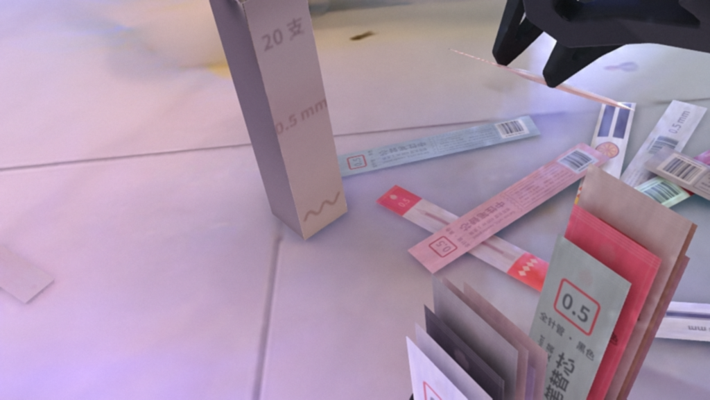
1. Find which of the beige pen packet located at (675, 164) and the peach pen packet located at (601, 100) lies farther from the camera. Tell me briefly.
Looks like the beige pen packet.
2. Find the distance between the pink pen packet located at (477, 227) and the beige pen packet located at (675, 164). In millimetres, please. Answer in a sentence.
That's roughly 152 mm.
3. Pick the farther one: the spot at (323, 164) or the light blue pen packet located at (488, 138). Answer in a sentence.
The farther one is the light blue pen packet located at (488, 138).
